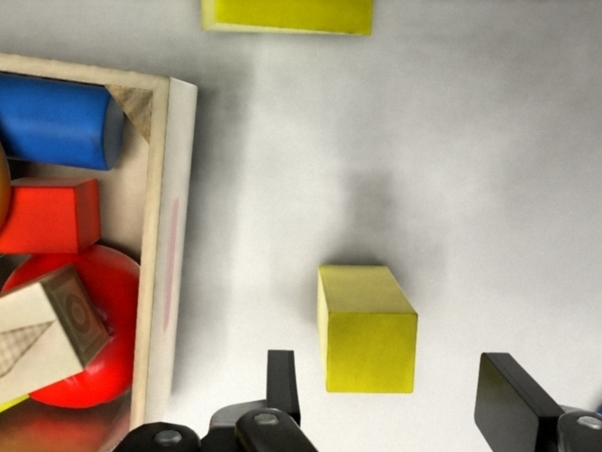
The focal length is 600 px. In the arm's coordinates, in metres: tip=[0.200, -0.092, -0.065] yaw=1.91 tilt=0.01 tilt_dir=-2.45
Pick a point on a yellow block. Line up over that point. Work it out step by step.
Yellow block: pixel (362, 329)
Where the gripper would land: (368, 345)
Offset right in the image: about -0.002 m
Offset up in the image: about 0.005 m
Image right, in the arm's axes = (cos(yaw), sin(yaw)) = (cos(1.91), sin(1.91)) = (-0.333, 0.943)
Image up, in the arm's axes = (-sin(yaw), cos(yaw)) = (-0.943, -0.333)
Move = offset right * image right + offset up * image up = -0.002 * (-0.333, 0.943) + 0.005 * (-0.943, -0.333) = (-0.004, -0.004) m
New position = tip + move = (0.200, -0.092) + (-0.004, -0.004) = (0.196, -0.096) m
Distance to move = sqrt((-0.004)^2 + (-0.004)^2) = 0.006 m
Lined up already (within 0.02 m)? 0.006 < 0.02, so yes
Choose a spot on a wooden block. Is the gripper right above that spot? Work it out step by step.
Wooden block: pixel (50, 312)
Where the gripper would land: (368, 345)
Offset right in the image: about -0.096 m
Offset up in the image: about 0.014 m
Image right, in the arm's axes = (cos(yaw), sin(yaw)) = (cos(1.91), sin(1.91)) = (-0.333, 0.943)
Image up, in the arm's axes = (-sin(yaw), cos(yaw)) = (-0.943, -0.333)
Move = offset right * image right + offset up * image up = -0.096 * (-0.333, 0.943) + 0.014 * (-0.943, -0.333) = (0.019, -0.095) m
New position = tip + move = (0.200, -0.092) + (0.019, -0.095) = (0.219, -0.187) m
Distance to move = sqrt(0.019^2 + (-0.095)^2) = 0.097 m
Lined up (within 0.02 m)? 0.097 >= 0.02, so no
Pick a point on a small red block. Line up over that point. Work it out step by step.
Small red block: pixel (27, 226)
Where the gripper would land: (368, 345)
Offset right in the image: about -0.117 m
Offset up in the image: about 0.032 m
Image right, in the arm's axes = (cos(yaw), sin(yaw)) = (cos(1.91), sin(1.91)) = (-0.333, 0.943)
Image up, in the arm's axes = (-sin(yaw), cos(yaw)) = (-0.943, -0.333)
Move = offset right * image right + offset up * image up = -0.117 * (-0.333, 0.943) + 0.032 * (-0.943, -0.333) = (0.009, -0.121) m
New position = tip + move = (0.200, -0.092) + (0.009, -0.121) = (0.209, -0.213) m
Distance to move = sqrt(0.009^2 + (-0.121)^2) = 0.121 m
Lined up already (within 0.02 m)? 0.121 >= 0.02, so no
